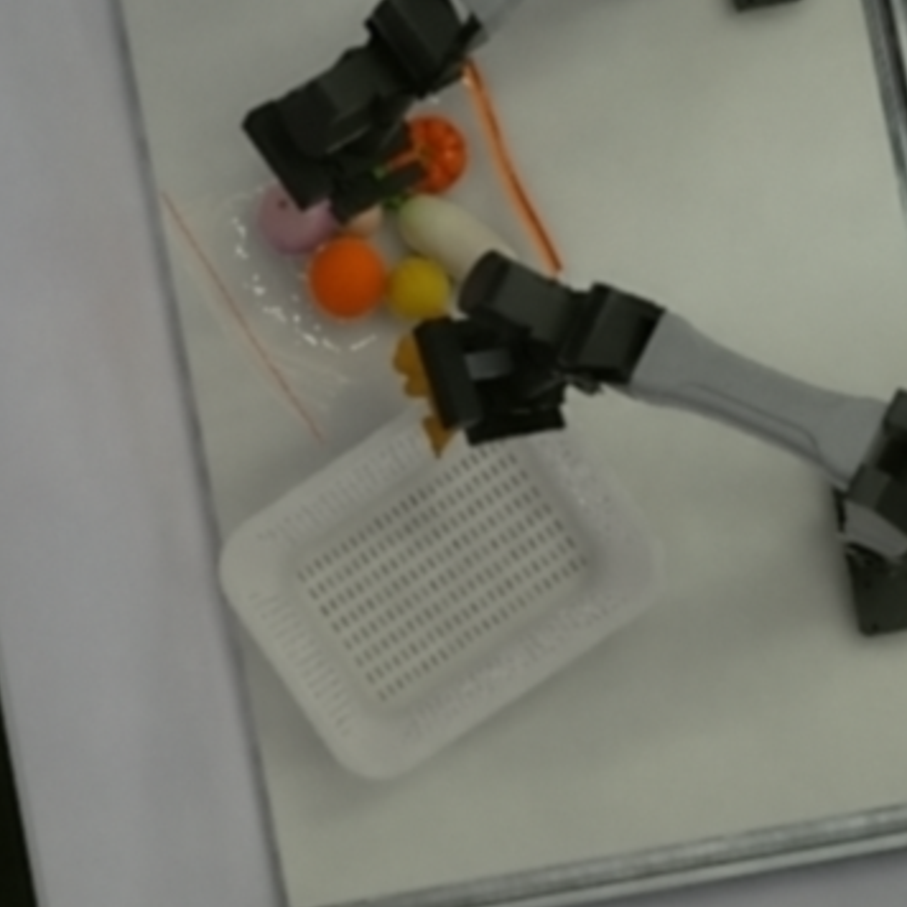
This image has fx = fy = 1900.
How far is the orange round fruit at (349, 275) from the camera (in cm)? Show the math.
Physical size ≈ 7.6 cm
Edge pixels: (318, 306), (375, 250)
Size in pixels = √((375 - 318)² + (306 - 250)²) = 80 px
Distance = focal length · physical size / size in pixels = 1900 · 7.6 / 80 = 180.5 cm
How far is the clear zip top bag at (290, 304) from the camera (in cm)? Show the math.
Physical size ≈ 23.7 cm
Edge pixels: (196, 198), (358, 381)
Size in pixels = √((358 - 196)² + (381 - 198)²) = 244 px
Distance = focal length · physical size / size in pixels = 1900 · 23.7 / 244 = 184.5 cm
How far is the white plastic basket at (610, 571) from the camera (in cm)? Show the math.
Physical size ≈ 35.9 cm
Edge pixels: (280, 677), (603, 458)
Size in pixels = √((603 - 280)² + (677 - 458)²) = 390 px
Distance = focal length · physical size / size in pixels = 1900 · 35.9 / 390 = 174.9 cm
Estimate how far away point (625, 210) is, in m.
1.851
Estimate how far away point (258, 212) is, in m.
1.839
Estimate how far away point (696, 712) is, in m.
1.839
